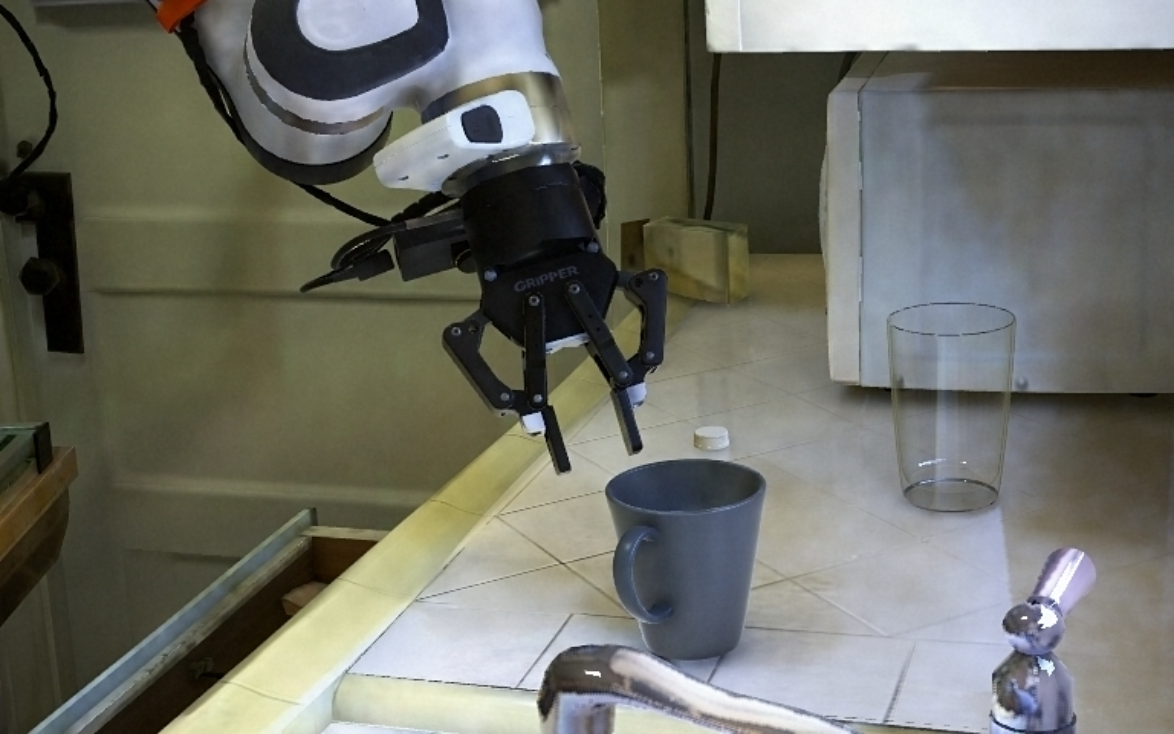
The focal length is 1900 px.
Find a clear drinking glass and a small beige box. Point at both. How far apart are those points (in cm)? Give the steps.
Clear drinking glass: pixel (940, 381), depth ≈ 126.9 cm
Small beige box: pixel (714, 250), depth ≈ 186.8 cm
Offset across the image ≈ 16.7 cm
Depth offset = 186.8 - 126.9 = 59.9 cm
Distance = sqrt(offset across the image^2 + depth offset^2) = sqrt(16.7^2 + 59.9^2) = 62.2 cm
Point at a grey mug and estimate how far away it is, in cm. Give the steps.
Position in the image: (708, 519)
Edges: (685, 458), (685, 660)
Apparent size = 660 - 458 = 202 px
Actual size ≈ 12.3 cm
Distance from the camera = focal length * actual size / apparent size = 1900 * 12.3 / 202 = 115.7 cm
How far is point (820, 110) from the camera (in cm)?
202.1
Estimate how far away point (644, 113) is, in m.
2.070
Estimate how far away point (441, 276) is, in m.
2.361
